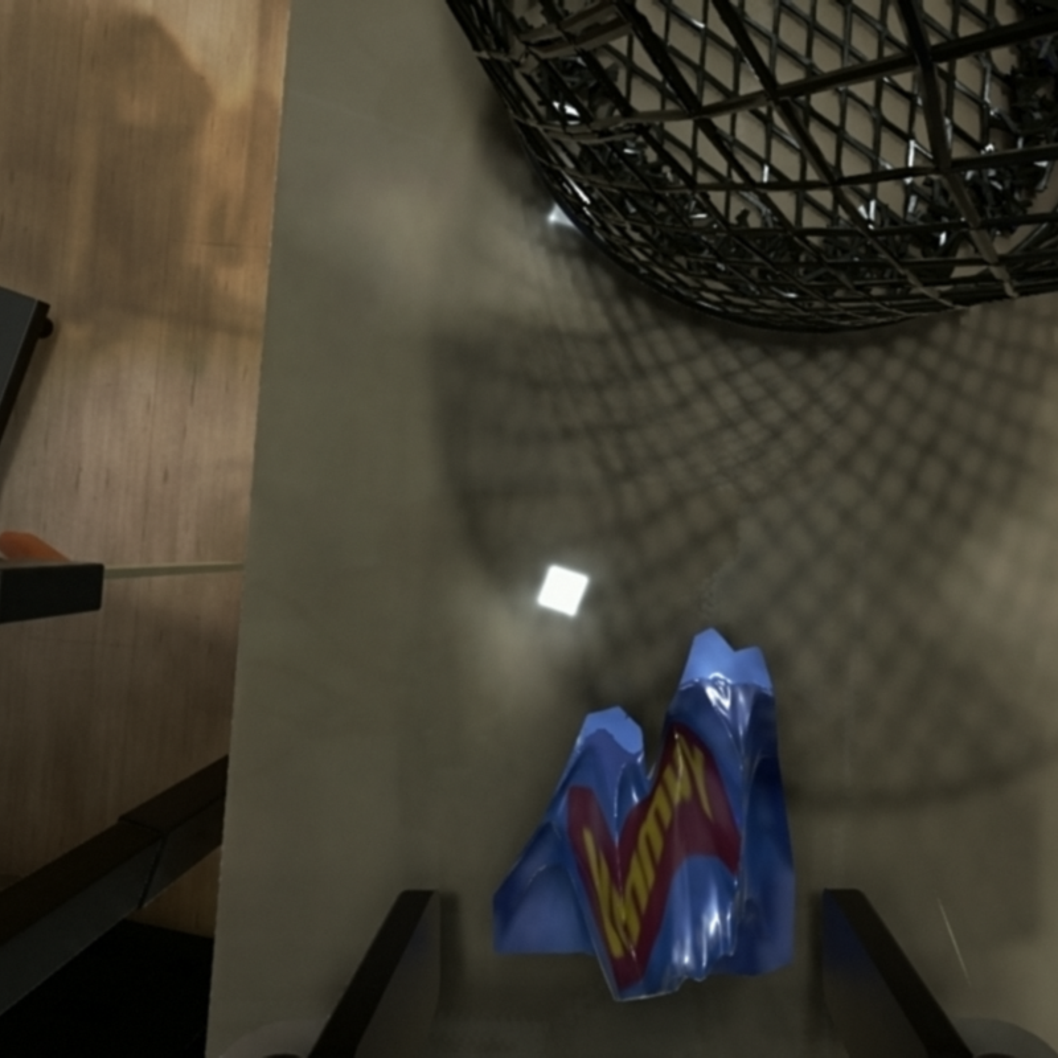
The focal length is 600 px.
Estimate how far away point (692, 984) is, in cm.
12.2
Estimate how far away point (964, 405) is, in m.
0.124
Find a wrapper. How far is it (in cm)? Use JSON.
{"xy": [619, 897], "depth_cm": 9.9}
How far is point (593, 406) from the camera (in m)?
0.123
